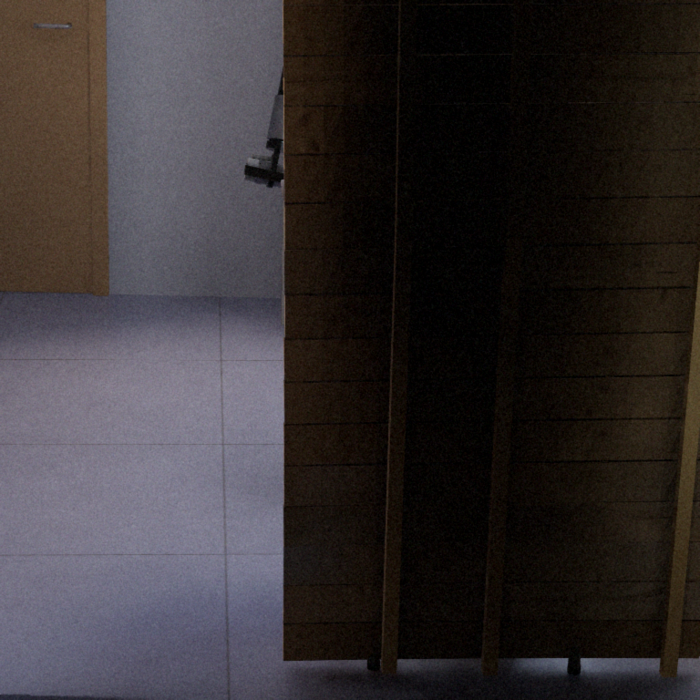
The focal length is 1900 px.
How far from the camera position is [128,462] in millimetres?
5452

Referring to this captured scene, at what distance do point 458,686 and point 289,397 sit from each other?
30.46 inches

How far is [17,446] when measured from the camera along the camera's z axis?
555.3cm

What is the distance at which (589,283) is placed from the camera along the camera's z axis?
393.8 cm

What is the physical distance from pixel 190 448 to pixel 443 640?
152.2 centimetres

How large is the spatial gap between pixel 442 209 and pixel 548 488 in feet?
2.247

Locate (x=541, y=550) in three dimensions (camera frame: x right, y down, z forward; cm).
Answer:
(42.1, 44.1, 417.5)

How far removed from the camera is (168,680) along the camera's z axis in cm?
419.7

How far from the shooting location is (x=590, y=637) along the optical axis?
4264 mm

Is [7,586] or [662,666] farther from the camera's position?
[7,586]

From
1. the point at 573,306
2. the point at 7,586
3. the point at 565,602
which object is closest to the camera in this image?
the point at 573,306

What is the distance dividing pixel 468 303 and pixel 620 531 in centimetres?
64.8

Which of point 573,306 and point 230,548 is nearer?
point 573,306

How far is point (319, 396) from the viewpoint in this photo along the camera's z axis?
3.992 m

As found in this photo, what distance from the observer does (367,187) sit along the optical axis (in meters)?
3.819

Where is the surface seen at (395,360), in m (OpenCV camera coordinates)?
(0.094, 0.022, 3.941)

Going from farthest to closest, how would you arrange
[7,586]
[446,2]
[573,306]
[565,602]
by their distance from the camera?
1. [7,586]
2. [565,602]
3. [573,306]
4. [446,2]

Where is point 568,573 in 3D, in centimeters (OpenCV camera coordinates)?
(48.2, 49.4, 420.0)

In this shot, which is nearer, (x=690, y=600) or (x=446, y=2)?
(x=446, y=2)

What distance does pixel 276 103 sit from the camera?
16.104ft

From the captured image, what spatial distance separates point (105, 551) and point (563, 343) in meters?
1.477

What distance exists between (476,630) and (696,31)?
140.7 centimetres

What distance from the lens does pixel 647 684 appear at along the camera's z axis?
13.908 ft
